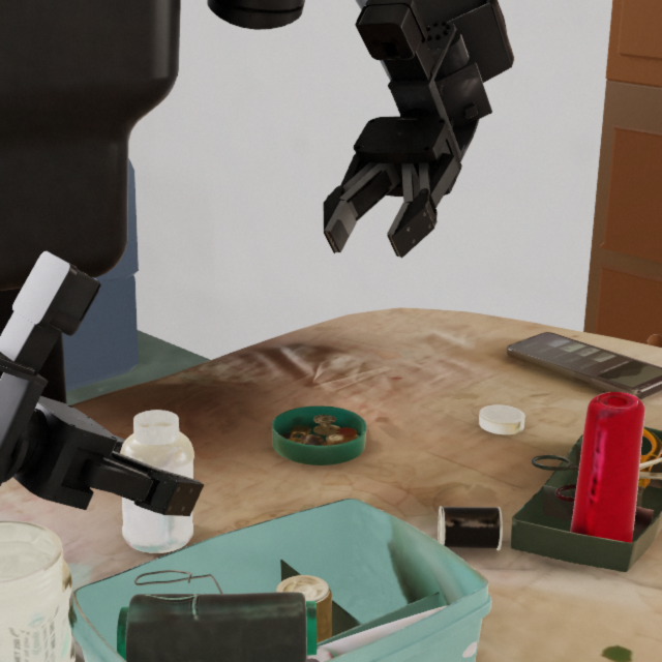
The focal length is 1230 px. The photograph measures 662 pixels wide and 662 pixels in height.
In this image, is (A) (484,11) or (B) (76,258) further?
(A) (484,11)

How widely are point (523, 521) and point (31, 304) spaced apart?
39.1 cm

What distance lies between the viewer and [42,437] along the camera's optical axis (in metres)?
0.836

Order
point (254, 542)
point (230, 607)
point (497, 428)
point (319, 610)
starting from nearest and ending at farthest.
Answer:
point (230, 607) < point (319, 610) < point (254, 542) < point (497, 428)

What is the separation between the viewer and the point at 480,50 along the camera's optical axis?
1.177m

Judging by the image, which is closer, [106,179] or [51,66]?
[51,66]

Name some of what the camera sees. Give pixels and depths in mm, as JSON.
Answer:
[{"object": "black thread spool", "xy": [474, 519], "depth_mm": 917}, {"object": "black smartphone", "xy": [543, 355], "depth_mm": 1297}, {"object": "red thread cone", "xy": [618, 492], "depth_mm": 893}]

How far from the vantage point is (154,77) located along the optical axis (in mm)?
1011

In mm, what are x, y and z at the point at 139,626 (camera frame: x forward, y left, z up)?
(700, 109, -168)

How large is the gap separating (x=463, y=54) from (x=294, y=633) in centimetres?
61.5

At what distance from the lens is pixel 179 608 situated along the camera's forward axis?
708mm

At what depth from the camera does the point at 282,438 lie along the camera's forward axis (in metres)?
1.069

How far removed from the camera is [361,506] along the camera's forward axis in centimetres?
86.5

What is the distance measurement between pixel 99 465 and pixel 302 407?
323 mm

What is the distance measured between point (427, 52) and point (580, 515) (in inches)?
16.64

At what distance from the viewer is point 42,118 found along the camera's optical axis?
0.984 meters

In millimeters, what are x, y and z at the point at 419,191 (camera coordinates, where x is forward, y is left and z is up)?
(1076, -77, 121)

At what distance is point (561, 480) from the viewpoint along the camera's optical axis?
3.349ft
